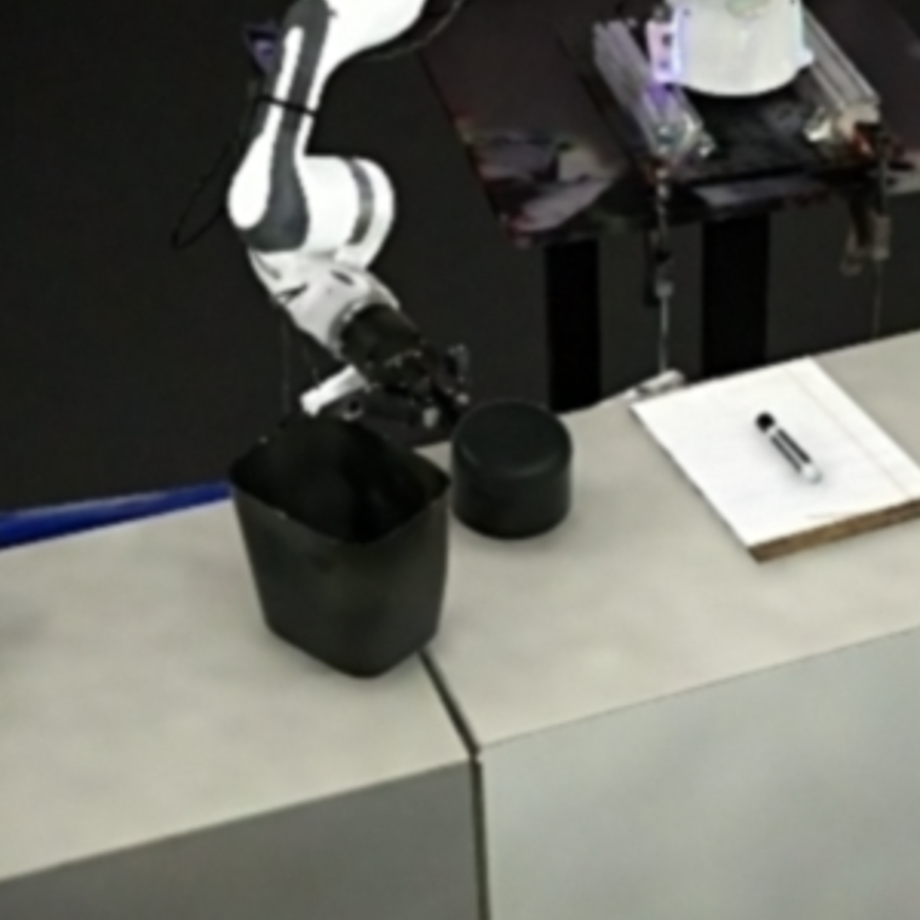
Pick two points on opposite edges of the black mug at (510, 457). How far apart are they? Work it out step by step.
Real span ≈ 13.8 cm
Edge pixels: (510, 398), (510, 538)
Apparent span = 538 - 398 = 140 px
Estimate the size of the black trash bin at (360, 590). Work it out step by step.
Real span ≈ 25.0 cm
Edge pixels: (321, 414), (387, 671)
Apparent span = √((387 - 321)² + (671 - 414)²) = 265 px
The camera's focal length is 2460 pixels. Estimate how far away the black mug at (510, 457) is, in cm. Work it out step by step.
Depth = focal length · real span / apparent span = 2460 · 13.8 / 140 = 242.5 cm
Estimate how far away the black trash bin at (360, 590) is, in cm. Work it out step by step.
Depth = focal length · real span / apparent span = 2460 · 25.0 / 265 = 232.1 cm
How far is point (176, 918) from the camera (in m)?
2.143
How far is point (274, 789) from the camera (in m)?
2.128
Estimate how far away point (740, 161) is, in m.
2.772
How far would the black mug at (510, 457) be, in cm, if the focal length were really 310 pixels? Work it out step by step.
Depth = focal length · real span / apparent span = 310 · 13.8 / 140 = 30.6 cm
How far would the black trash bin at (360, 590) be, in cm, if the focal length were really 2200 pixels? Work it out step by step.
Depth = focal length · real span / apparent span = 2200 · 25.0 / 265 = 207.5 cm
